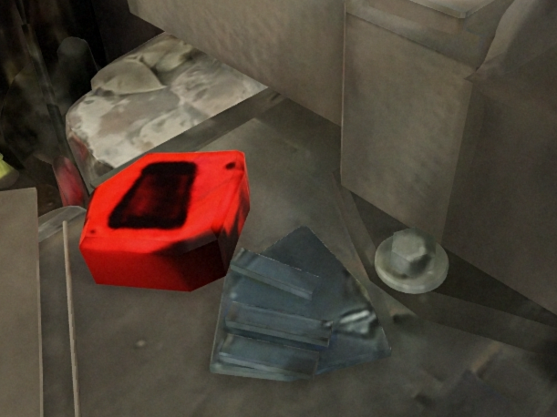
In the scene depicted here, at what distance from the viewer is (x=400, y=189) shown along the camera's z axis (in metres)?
0.258

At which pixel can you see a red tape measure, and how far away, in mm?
(163, 205), 264 mm

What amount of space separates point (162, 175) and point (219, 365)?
9.5 centimetres

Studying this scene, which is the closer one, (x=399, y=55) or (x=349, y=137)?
(x=399, y=55)

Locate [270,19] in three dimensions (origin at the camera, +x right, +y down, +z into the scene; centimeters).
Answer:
(-0.4, -9.3, 28.8)

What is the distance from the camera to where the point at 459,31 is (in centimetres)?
19.8

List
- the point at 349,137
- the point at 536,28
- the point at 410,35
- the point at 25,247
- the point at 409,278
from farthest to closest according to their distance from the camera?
the point at 25,247, the point at 349,137, the point at 409,278, the point at 410,35, the point at 536,28

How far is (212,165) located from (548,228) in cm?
15.2

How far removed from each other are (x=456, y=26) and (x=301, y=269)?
0.124 metres

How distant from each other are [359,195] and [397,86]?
71 millimetres

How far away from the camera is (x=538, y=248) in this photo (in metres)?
0.219

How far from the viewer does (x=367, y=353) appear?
232 mm

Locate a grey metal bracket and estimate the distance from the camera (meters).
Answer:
(279, 331), 0.237 meters

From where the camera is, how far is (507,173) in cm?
21.3

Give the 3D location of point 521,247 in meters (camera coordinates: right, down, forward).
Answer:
(0.096, 0.015, 0.224)

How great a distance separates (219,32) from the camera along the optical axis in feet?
1.074

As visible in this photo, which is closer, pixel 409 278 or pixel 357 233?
pixel 409 278

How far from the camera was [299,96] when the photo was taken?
1.001 feet

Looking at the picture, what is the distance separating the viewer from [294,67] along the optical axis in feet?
0.969
